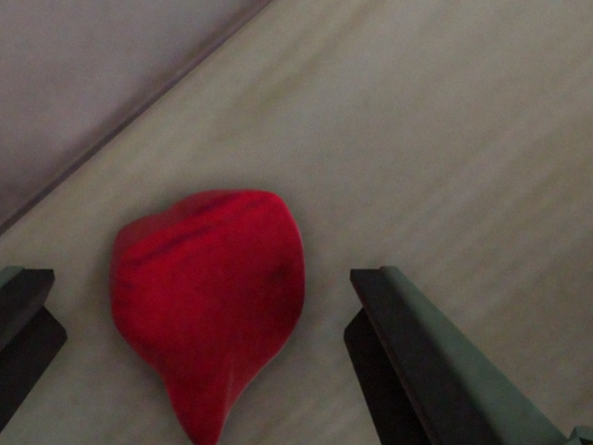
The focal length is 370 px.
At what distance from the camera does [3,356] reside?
0.242 ft

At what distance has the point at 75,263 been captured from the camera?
11.6 centimetres

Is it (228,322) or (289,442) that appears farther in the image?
(289,442)

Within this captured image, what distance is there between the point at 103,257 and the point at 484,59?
6.00 inches

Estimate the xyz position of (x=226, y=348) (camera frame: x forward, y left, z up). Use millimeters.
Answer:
(87, 17, -30)

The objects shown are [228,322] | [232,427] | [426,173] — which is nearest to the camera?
[228,322]

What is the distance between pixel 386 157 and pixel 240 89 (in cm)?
5.7

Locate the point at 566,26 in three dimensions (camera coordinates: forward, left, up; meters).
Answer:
(0.152, -0.098, 0.073)

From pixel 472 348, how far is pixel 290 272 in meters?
0.046

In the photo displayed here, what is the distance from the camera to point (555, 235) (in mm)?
138

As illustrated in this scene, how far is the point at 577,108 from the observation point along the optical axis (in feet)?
0.482

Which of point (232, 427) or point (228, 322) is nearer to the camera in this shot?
point (228, 322)

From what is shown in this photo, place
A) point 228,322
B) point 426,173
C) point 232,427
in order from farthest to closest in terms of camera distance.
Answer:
point 426,173
point 232,427
point 228,322

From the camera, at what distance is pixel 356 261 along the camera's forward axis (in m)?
0.128

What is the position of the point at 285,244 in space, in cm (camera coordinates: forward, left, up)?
(9.9, 0.3, -0.6)

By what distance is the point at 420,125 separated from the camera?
139mm

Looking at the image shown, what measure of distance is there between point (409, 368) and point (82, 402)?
0.102 m

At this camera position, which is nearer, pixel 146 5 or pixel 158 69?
pixel 146 5

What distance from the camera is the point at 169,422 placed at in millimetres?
112

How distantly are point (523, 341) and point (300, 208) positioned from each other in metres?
0.083

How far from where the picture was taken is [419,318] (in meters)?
0.077

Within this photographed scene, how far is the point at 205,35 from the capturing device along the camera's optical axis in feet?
0.447

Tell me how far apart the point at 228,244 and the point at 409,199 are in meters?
0.070
